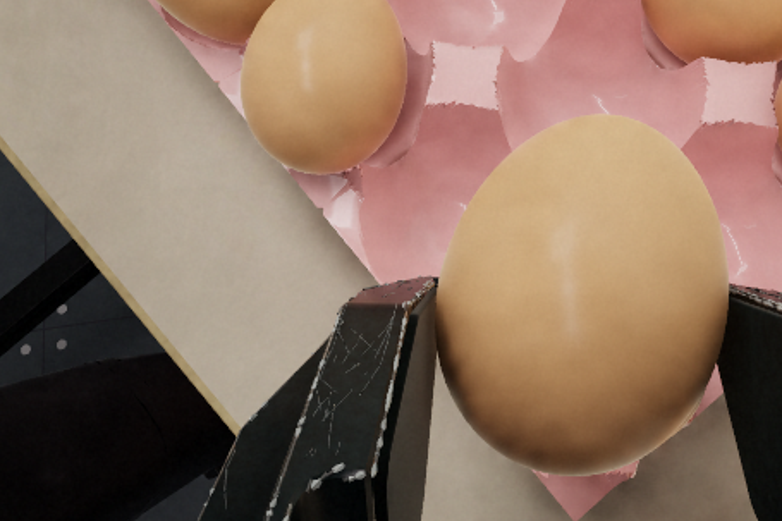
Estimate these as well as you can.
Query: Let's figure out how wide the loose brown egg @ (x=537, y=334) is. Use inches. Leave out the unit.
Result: 1.4
